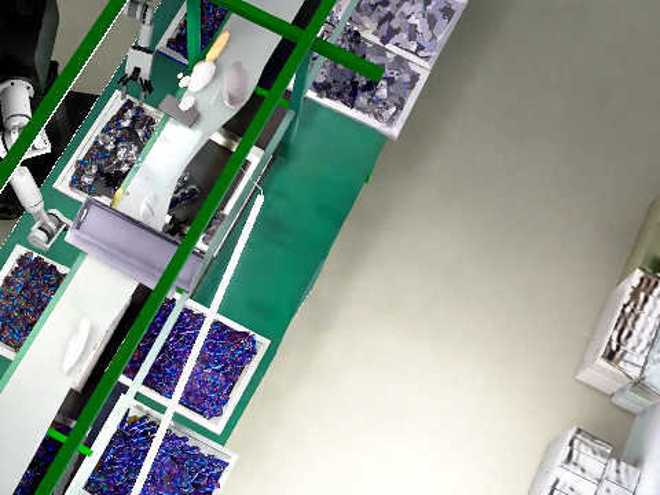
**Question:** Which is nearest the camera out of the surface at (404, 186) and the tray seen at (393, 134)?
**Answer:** The tray seen at (393, 134)

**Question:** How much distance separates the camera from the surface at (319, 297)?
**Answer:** 5.11 meters

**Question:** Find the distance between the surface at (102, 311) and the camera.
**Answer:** 3.75 meters

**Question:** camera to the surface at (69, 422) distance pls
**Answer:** 3.98 meters

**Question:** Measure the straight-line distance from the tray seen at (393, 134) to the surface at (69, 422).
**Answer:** 1.69 meters

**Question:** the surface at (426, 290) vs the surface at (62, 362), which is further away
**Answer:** The surface at (426, 290)

